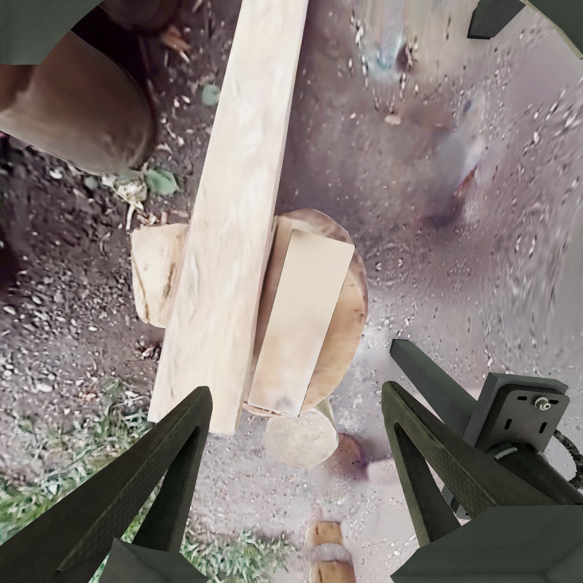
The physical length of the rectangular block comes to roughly 6.7 inches.
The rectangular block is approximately 2.1 inches in width.
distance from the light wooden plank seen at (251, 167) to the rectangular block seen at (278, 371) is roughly 7.6 inches
